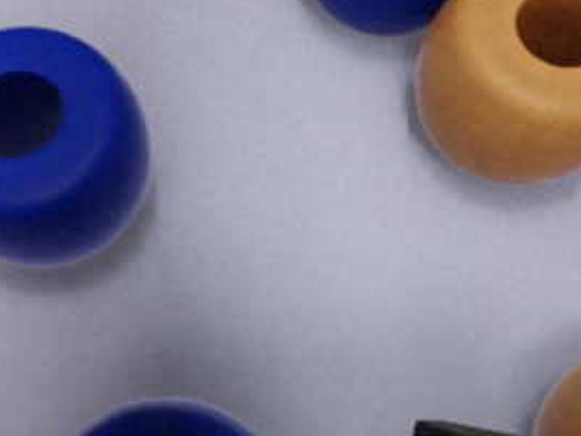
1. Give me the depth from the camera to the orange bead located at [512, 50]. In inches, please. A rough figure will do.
4 in
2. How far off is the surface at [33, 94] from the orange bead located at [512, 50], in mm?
57 mm
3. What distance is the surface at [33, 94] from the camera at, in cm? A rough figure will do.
9 cm
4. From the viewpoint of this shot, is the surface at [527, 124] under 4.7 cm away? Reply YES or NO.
NO
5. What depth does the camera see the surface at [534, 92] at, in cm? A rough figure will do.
9 cm
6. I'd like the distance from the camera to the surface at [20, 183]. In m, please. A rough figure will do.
0.08 m
